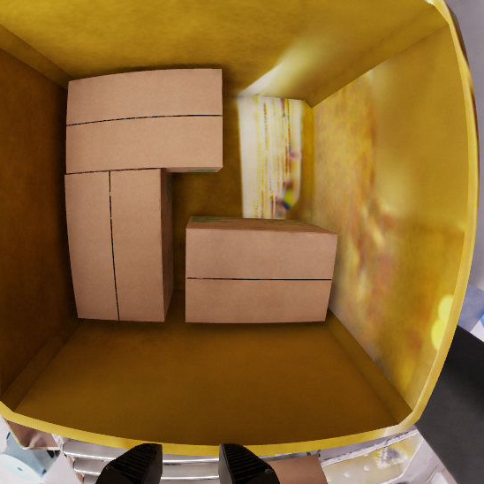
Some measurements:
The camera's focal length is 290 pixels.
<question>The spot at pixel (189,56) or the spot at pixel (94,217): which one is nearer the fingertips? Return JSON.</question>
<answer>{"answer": "spot at pixel (94,217)"}</answer>
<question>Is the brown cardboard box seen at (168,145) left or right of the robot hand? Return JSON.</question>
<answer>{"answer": "left"}</answer>
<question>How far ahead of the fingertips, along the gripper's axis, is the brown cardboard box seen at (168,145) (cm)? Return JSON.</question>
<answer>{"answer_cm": 9.6}</answer>
